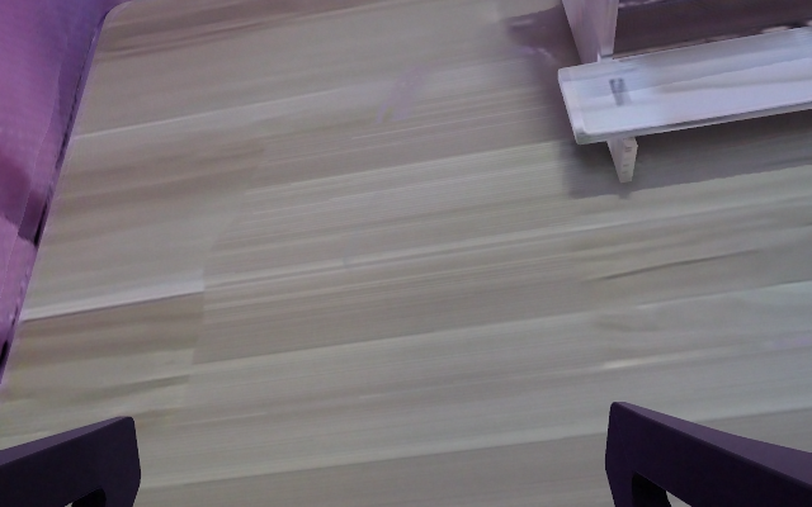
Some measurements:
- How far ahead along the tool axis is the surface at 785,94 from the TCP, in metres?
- Approx. 0.322 metres.
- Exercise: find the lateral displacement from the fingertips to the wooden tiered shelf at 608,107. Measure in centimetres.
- 13.6 centimetres right, roughly.
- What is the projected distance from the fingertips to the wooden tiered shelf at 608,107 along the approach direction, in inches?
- Around 13.3 inches forward.
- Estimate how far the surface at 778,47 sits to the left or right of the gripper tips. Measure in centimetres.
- Approximately 24.9 centimetres right.
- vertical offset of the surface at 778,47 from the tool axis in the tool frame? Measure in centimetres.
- Shift 6.7 centimetres up.
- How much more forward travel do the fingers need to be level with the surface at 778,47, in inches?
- Roughly 14.0 inches.
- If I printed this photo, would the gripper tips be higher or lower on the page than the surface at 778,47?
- The gripper tips are lower in the photo.
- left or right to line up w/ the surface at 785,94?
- Right, I think.
